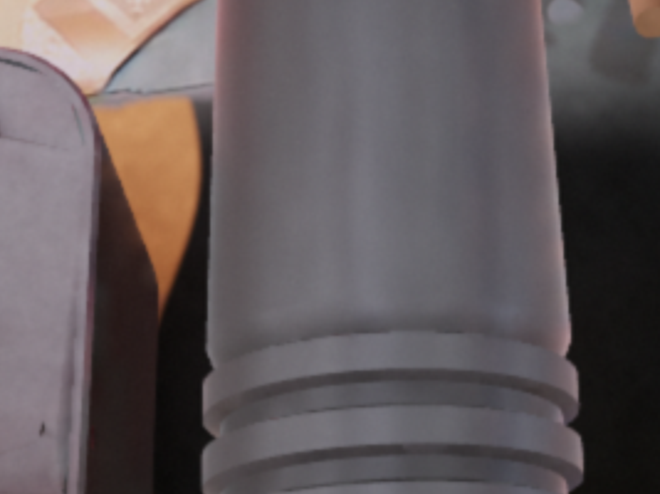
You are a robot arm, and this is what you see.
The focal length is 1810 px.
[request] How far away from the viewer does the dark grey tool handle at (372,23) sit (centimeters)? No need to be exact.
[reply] 15 centimetres
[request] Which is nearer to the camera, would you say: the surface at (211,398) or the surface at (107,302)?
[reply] the surface at (211,398)
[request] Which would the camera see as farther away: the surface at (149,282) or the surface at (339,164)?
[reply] the surface at (149,282)
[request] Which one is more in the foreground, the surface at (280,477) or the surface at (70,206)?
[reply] the surface at (280,477)
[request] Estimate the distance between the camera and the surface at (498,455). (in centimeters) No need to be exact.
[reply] 14 centimetres
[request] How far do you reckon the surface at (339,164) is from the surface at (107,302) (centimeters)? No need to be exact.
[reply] 61 centimetres
